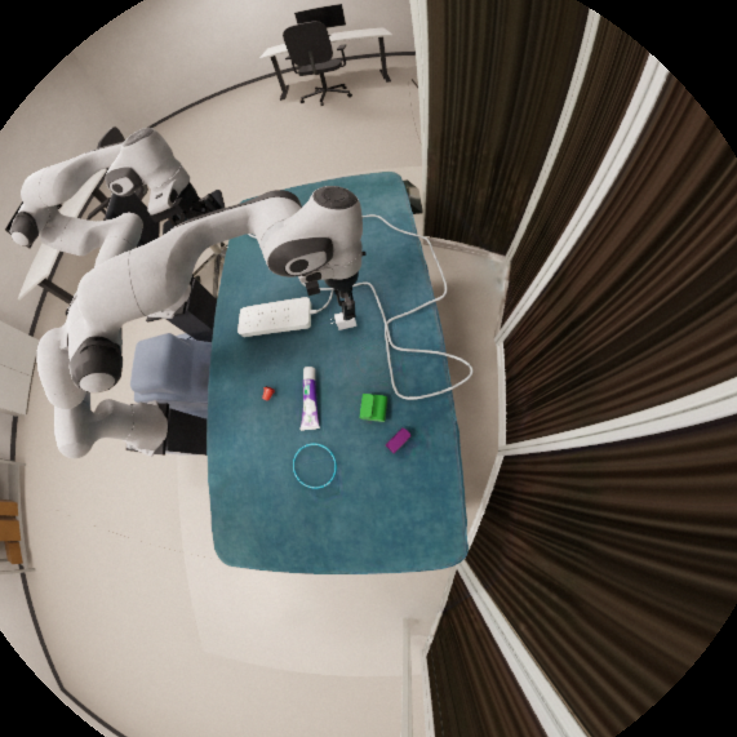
When you look at this picture and think about how far things are from the camera, which would you say is nearer, the white power strip at (x=298, y=311) or the surface at (x=66, y=414)?
=> the surface at (x=66, y=414)
Which sits further from the lens, the surface at (x=555, y=636) or the surface at (x=88, y=288)?
=> the surface at (x=555, y=636)
How far away from the viewer does the surface at (x=176, y=563) sit?
=> 49.7 inches
What distance separates the white power strip at (x=298, y=311) from the surface at (x=66, y=414)?
=> 27.4 inches
the depth at the surface at (x=562, y=333)?
=> 31.3 inches
Which is farther from the spot the photo was taken from, the surface at (x=83, y=356) or the surface at (x=303, y=587)?
=> the surface at (x=303, y=587)
